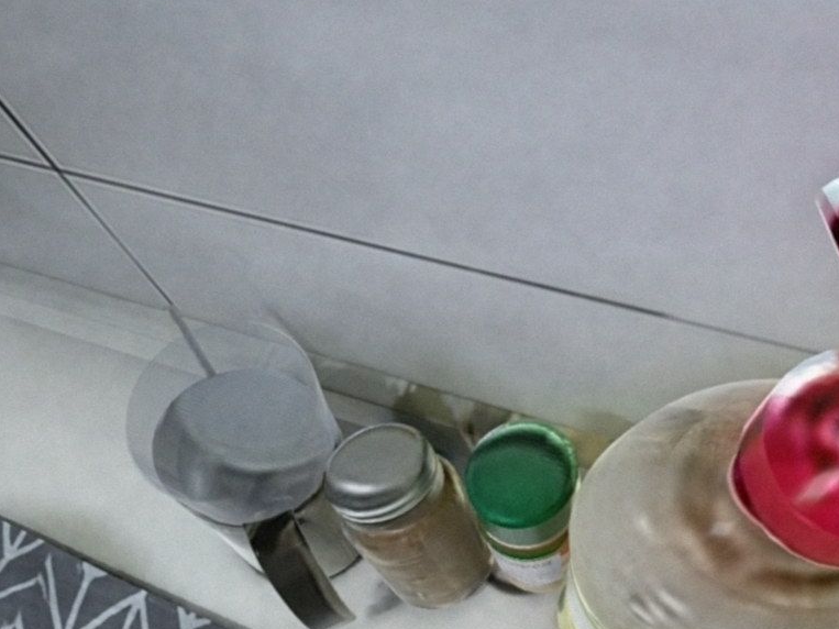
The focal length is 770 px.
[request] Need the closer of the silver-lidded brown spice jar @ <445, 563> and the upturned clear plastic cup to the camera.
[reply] The upturned clear plastic cup.
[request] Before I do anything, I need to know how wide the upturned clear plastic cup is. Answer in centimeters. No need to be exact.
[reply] About 7 cm.
